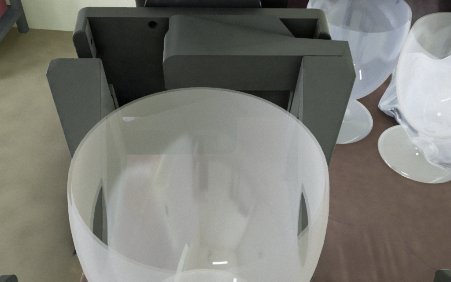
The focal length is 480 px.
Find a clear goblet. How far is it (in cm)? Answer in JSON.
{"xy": [239, 195], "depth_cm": 19.0}
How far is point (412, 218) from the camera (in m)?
0.34
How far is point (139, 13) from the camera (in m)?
0.19
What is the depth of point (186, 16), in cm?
18.8
